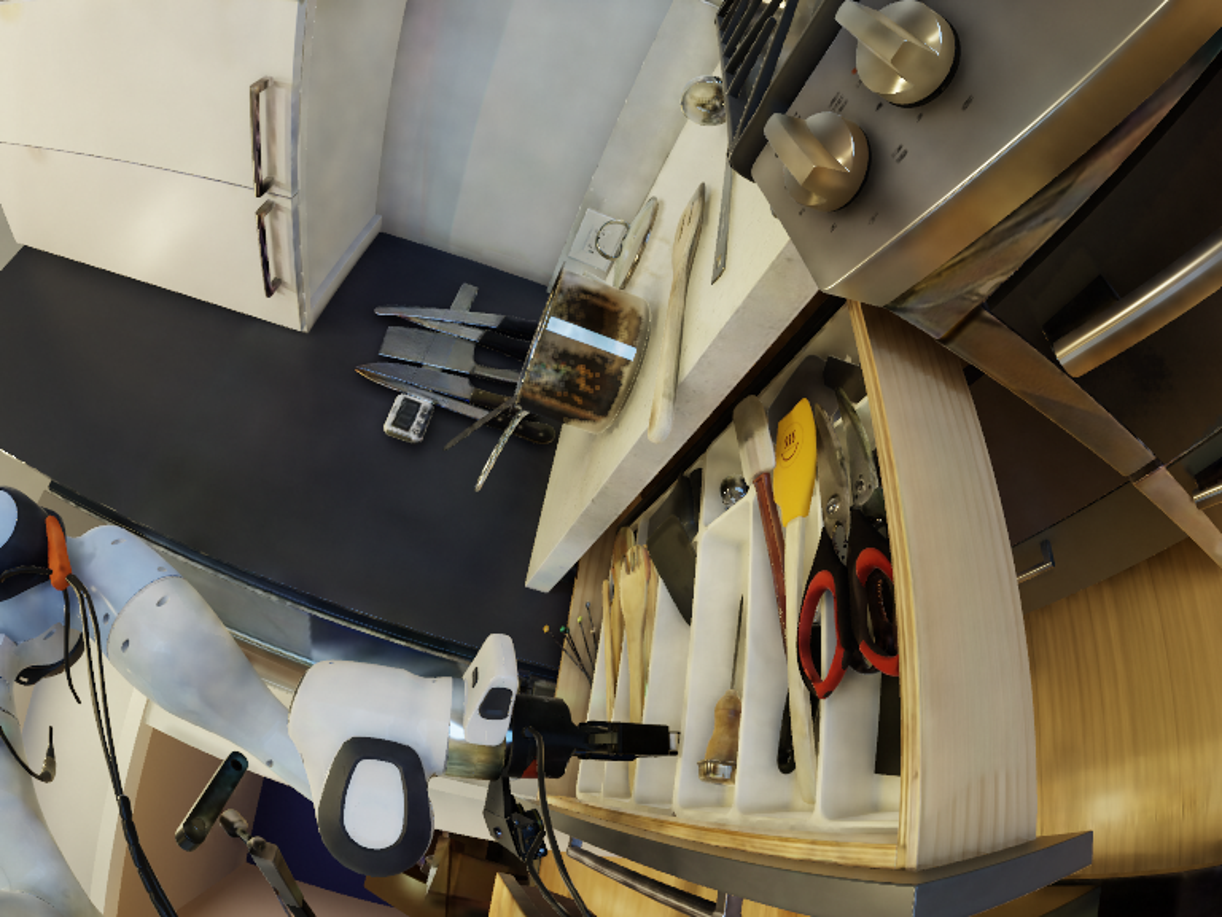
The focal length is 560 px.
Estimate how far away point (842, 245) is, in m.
0.235
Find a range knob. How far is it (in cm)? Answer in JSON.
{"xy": [840, 147], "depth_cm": 21.0}
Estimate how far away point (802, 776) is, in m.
0.330
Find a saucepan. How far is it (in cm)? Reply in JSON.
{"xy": [581, 354], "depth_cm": 51.7}
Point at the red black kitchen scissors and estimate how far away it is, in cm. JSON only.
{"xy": [853, 583], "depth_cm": 30.9}
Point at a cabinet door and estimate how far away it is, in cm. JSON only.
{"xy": [198, 214], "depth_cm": 65.2}
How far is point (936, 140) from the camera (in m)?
0.178
